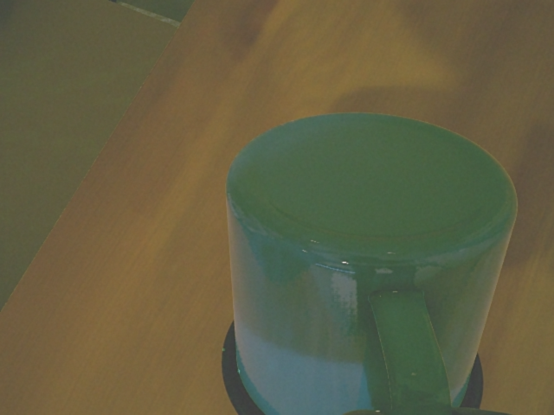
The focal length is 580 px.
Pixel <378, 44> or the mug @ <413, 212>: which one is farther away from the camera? pixel <378, 44>
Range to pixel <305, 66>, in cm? 29.6
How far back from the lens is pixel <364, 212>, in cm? 14.6
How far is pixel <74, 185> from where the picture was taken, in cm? 45.5
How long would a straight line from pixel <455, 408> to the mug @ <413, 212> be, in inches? 1.9
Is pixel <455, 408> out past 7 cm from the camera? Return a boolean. true
